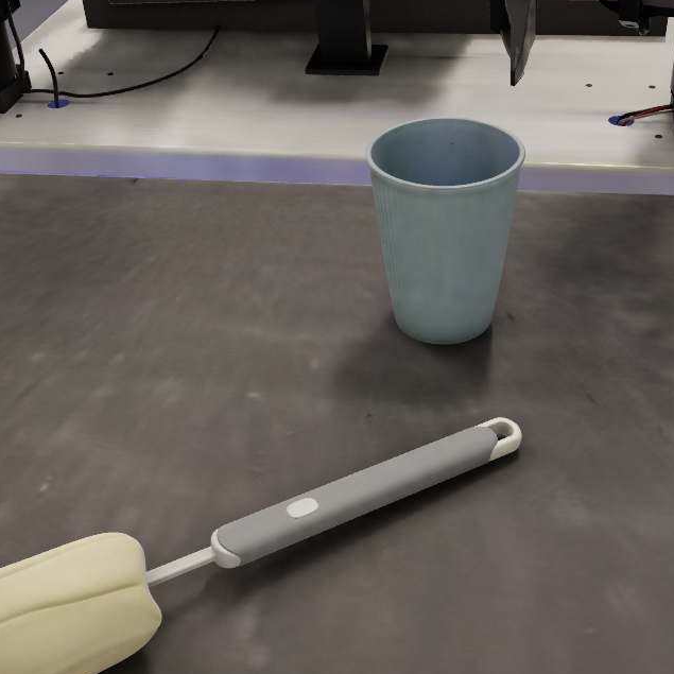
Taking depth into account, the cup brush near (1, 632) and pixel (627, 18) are 18 in apart.
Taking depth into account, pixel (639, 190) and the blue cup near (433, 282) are 11 in apart.
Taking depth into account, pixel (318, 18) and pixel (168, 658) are 24 in apart.
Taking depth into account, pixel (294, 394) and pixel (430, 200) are 5 in apart.
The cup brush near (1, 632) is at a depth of 15 in.
